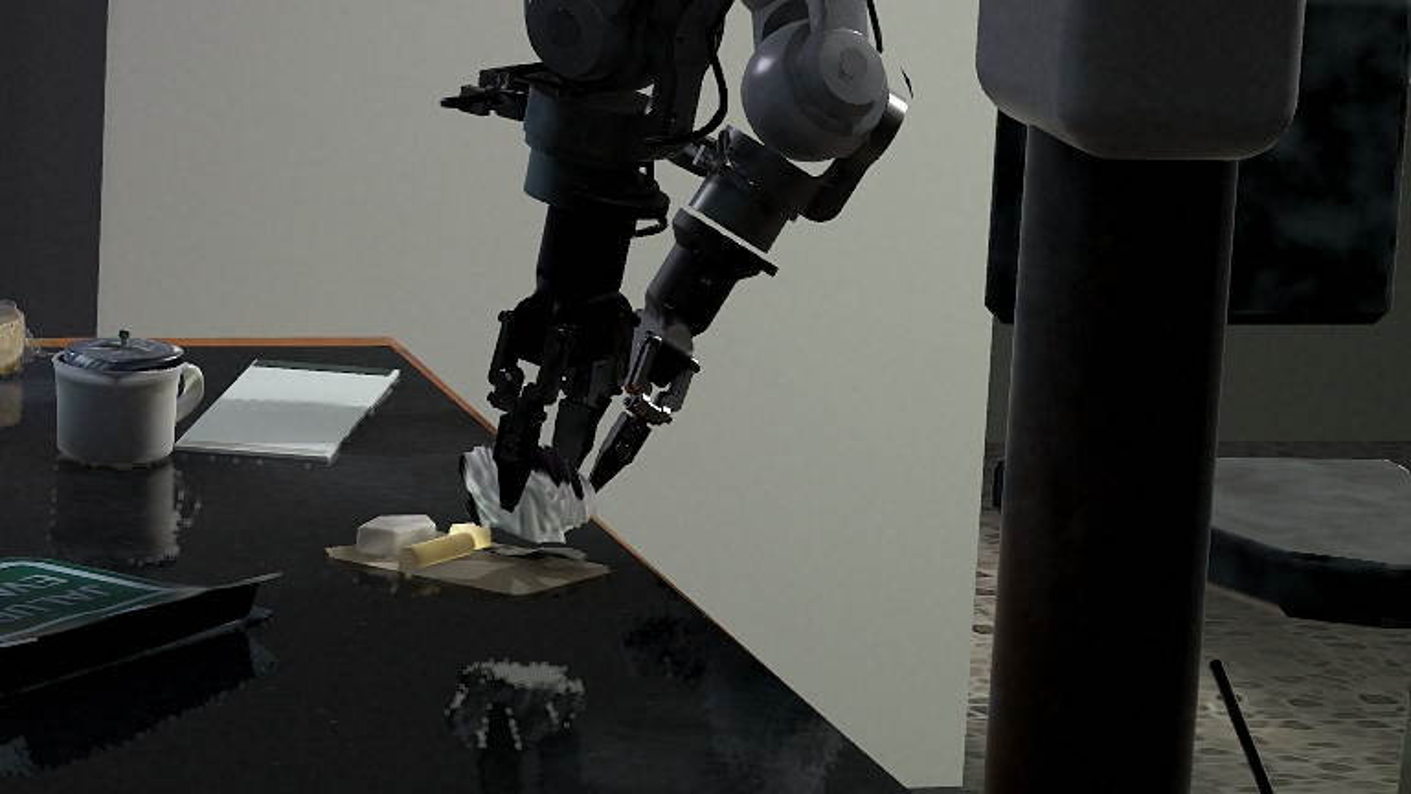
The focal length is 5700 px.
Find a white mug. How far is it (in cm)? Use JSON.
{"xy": [98, 429], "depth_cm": 353.7}
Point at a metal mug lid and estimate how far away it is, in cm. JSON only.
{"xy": [131, 359], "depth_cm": 353.0}
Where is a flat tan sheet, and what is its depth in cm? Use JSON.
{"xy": [557, 574], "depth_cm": 330.7}
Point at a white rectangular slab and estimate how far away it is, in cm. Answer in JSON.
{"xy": [243, 423], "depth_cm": 367.4}
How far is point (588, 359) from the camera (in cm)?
322.1
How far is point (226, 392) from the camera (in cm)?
377.1
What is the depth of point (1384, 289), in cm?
505.2
